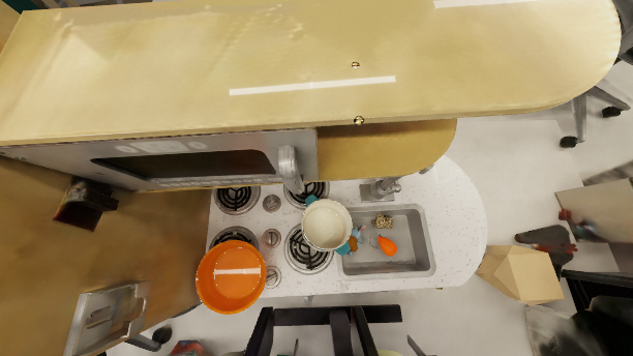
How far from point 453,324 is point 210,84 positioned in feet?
4.365

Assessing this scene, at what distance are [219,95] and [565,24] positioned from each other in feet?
1.095

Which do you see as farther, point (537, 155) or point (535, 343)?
point (537, 155)

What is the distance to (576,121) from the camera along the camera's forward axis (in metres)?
1.162

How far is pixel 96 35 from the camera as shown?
203 mm

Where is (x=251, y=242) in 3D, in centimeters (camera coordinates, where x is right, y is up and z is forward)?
(-17.4, -17.3, 53.8)

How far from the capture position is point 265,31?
20.0cm

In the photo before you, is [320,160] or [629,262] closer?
[320,160]

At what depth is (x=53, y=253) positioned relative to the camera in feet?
0.765

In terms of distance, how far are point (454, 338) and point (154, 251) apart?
4.140 ft

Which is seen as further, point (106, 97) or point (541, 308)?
point (541, 308)

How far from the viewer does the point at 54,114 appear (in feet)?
0.580

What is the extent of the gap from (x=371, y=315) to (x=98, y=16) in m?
1.203

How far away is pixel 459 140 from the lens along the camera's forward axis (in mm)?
1240

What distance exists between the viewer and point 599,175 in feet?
3.793

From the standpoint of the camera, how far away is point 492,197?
3.716 ft

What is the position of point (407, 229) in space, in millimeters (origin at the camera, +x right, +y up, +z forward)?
(274, -155, 609)

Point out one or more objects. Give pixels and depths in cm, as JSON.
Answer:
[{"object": "microwave door", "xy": [229, 162], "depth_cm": 26.1}, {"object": "cardboard box", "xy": [616, 220], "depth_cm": 90.4}, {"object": "tan faceted block", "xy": [536, 269], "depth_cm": 86.1}, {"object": "orange bowl", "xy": [224, 288], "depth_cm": 49.6}, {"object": "white pot", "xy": [330, 227], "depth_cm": 53.7}]
